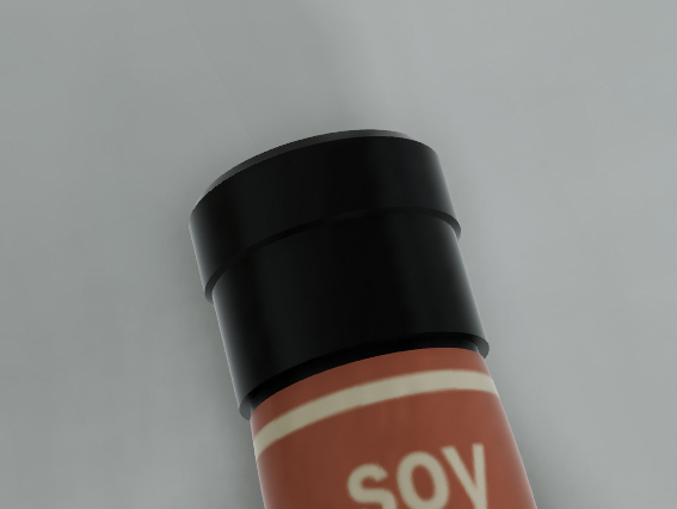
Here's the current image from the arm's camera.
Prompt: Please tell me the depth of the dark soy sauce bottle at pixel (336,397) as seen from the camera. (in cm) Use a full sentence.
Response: Seen from the camera, the dark soy sauce bottle at pixel (336,397) lies at a depth of 17.5 cm.

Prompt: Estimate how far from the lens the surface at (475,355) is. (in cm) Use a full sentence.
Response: The surface at (475,355) is at a depth of 18.4 cm.

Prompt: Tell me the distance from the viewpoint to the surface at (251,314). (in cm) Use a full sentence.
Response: Along the camera's viewing axis, the surface at (251,314) is 18.2 cm out.

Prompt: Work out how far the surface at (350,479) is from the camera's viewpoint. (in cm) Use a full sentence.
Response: The scene depth at the surface at (350,479) is 17.2 cm.

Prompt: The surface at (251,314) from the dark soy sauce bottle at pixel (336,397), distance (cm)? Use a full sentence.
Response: In the real scene, the surface at (251,314) and the dark soy sauce bottle at pixel (336,397) are separated by 1.5 cm, point to point.

